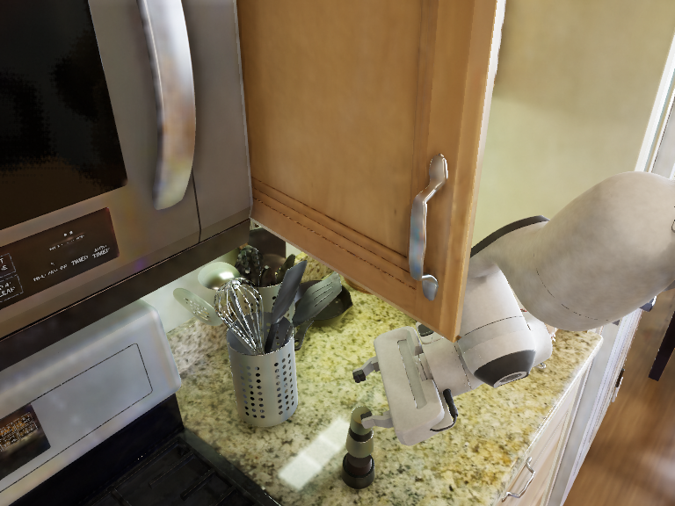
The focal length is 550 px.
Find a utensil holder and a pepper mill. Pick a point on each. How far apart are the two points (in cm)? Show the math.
Utensil holder: at (245, 380), depth ≈ 96.1 cm
Pepper mill: at (359, 473), depth ≈ 88.9 cm
Gap in the image plane ≈ 23.7 cm
Depth gap = 96.1 - 88.9 = 7.2 cm
Distance = √(gap in the image plane² + depth gap²) = √(23.7² + 7.2²) = 24.8 cm
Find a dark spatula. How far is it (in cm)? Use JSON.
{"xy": [282, 305], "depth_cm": 98.4}
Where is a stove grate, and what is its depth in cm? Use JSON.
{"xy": [232, 489], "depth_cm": 85.4}
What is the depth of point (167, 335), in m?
1.09
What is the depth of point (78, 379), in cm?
79.4
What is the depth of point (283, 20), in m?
0.48
